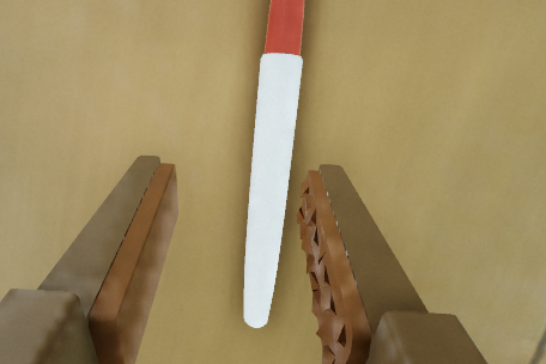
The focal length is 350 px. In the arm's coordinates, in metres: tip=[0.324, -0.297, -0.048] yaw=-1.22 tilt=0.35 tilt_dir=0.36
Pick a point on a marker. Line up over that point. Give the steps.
Marker: pixel (272, 115)
Going straight down, the gripper lands at: (241, 158)
Error right in the picture ≈ 0.009 m
Error up in the picture ≈ 0.015 m
Picture right, in the arm's axes = (cos(yaw), sin(yaw)) = (cos(-1.22), sin(-1.22)) = (0.344, -0.939)
Picture up, in the arm's axes = (-sin(yaw), cos(yaw)) = (0.939, 0.344)
Move = error right × picture right + error up × picture up = 0.009 × (0.344, -0.939) + 0.015 × (0.939, 0.344) = (0.017, -0.003) m
Goal = tip + move = (0.324, -0.297) + (0.017, -0.003) = (0.341, -0.300) m
Length of the move = √(0.017² + (-0.003)²) = 0.017 m
Lined up already (within 0.02 m)? 0.017 < 0.02, so yes
